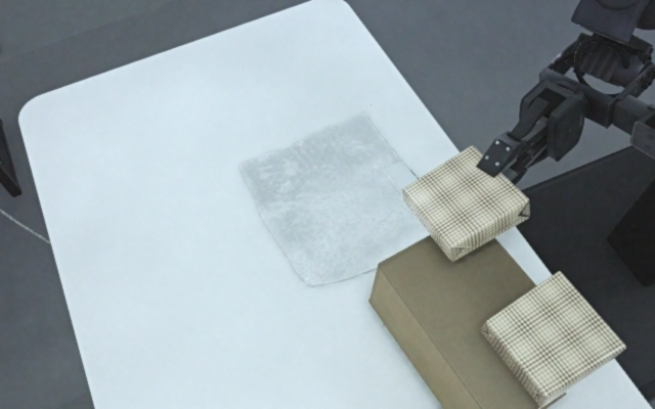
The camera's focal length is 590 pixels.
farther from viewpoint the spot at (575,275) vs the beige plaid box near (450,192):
the spot at (575,275)
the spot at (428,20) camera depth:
86.7 inches
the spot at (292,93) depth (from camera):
38.2 inches
